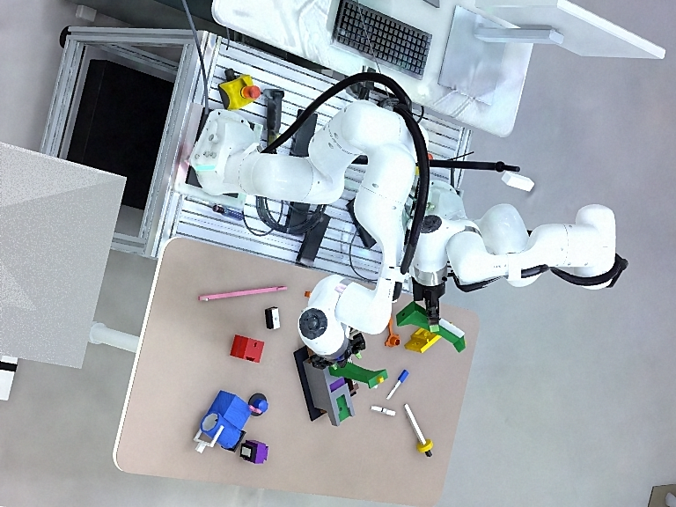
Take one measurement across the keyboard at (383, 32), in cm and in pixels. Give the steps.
True size ≈ 13.9 cm
Edge pixels: (372, 61), (390, 16)
Size in pixels = √((390 − 372)² + (61 − 16)²) = 48 px
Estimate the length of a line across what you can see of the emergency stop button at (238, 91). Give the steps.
True size ≈ 10.6 cm
Edge pixels: (227, 68), (245, 105)
Size in pixels = √((245 − 227)² + (105 − 68)²) = 41 px
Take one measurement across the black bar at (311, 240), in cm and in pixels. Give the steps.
True size ≈ 14.6 cm
Edge pixels: (303, 263), (322, 215)
Size in pixels = √((322 − 303)² + (263 − 215)²) = 52 px
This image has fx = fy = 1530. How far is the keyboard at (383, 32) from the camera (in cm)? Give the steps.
Depth = focal length × true size / size in pixels = 1530 × 13.9 / 48 = 443.1 cm
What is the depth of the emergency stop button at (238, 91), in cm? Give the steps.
Depth = focal length × true size / size in pixels = 1530 × 10.6 / 41 = 395.6 cm
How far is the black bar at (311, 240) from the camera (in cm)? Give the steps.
Depth = focal length × true size / size in pixels = 1530 × 14.6 / 52 = 429.6 cm
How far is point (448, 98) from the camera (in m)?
4.496
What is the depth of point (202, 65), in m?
3.931
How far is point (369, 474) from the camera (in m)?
4.358
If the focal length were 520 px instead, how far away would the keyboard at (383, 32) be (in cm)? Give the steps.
Depth = focal length × true size / size in pixels = 520 × 13.9 / 48 = 150.6 cm
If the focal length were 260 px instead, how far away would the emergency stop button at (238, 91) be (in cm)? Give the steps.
Depth = focal length × true size / size in pixels = 260 × 10.6 / 41 = 67.2 cm
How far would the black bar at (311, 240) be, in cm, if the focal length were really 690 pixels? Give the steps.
Depth = focal length × true size / size in pixels = 690 × 14.6 / 52 = 193.7 cm
